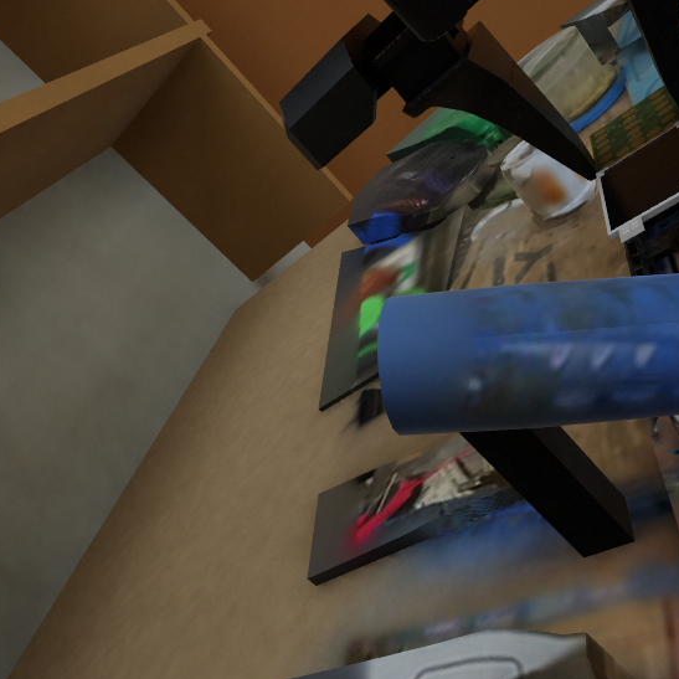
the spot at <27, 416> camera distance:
553 millimeters
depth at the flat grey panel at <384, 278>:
459 millimeters
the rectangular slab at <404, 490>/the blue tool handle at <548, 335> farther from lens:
the rectangular slab
